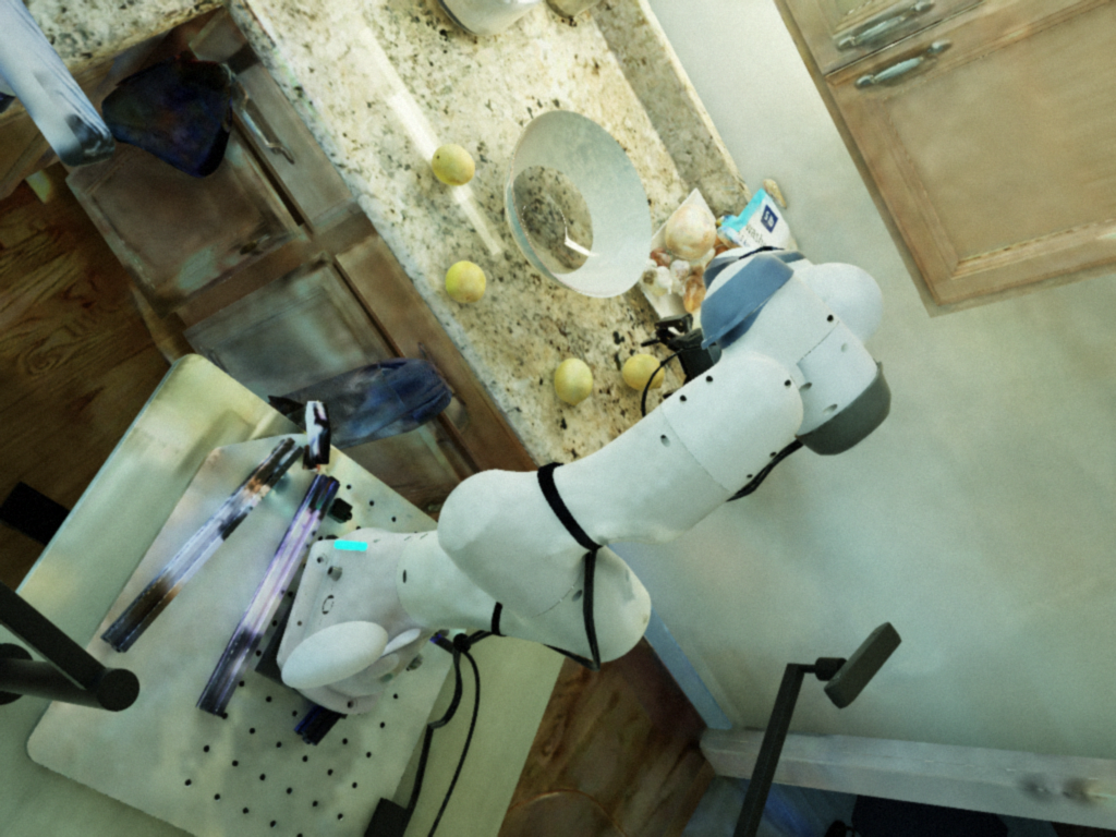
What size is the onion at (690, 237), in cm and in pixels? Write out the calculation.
Actual size ≈ 9.5 cm
Edge pixels: (690, 204), (690, 259)
Apparent size = 259 - 204 = 55 px
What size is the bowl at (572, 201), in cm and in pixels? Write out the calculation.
Actual size ≈ 29.5 cm
Edge pixels: (532, 120), (620, 294)
Apparent size = √((620 - 532)² + (294 - 120)²) = 195 px
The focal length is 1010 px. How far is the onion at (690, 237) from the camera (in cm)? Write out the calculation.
Depth = focal length × actual size / apparent size = 1010 × 9.5 / 55 = 174.5 cm
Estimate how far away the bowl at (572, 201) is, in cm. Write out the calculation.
Depth = focal length × actual size / apparent size = 1010 × 29.5 / 195 = 152.8 cm
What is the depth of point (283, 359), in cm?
185.7
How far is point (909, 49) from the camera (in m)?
1.202
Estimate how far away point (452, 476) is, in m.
1.745
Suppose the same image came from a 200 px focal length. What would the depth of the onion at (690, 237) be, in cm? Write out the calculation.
Depth = focal length × actual size / apparent size = 200 × 9.5 / 55 = 34.5 cm
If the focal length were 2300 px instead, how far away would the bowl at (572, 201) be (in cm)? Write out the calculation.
Depth = focal length × actual size / apparent size = 2300 × 29.5 / 195 = 347.9 cm
